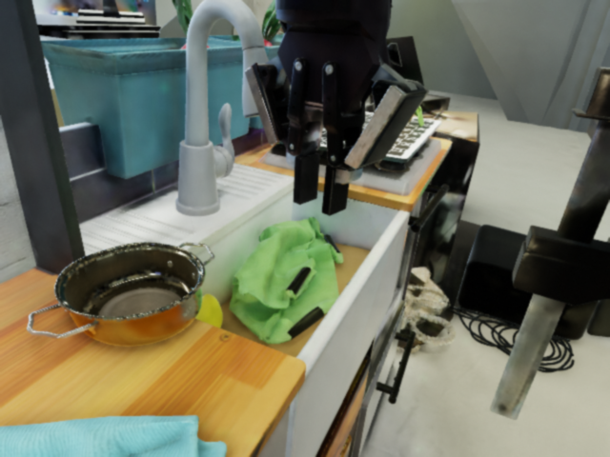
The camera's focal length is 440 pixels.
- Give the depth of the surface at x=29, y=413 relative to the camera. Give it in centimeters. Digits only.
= 23.9
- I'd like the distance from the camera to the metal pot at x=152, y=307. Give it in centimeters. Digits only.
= 32.7
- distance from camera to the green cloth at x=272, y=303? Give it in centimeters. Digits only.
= 45.0
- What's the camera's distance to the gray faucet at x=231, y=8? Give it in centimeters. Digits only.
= 36.9
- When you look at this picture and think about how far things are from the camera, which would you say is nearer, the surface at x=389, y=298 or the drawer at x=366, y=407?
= surface at x=389, y=298
